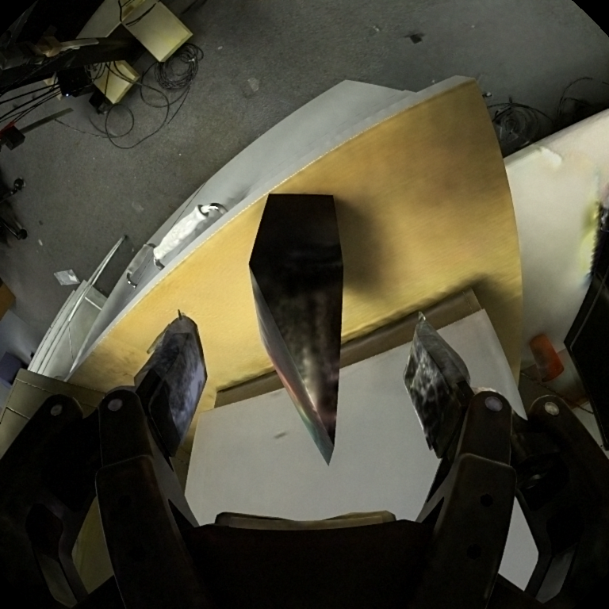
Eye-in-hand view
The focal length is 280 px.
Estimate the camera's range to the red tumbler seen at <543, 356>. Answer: 55.4 cm
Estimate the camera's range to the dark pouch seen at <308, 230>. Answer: 14.7 cm
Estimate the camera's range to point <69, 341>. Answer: 124.7 cm
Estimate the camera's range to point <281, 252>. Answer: 13.3 cm
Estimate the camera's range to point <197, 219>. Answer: 28.2 cm
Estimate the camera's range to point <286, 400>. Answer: 27.6 cm
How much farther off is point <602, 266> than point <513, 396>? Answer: 24.1 cm
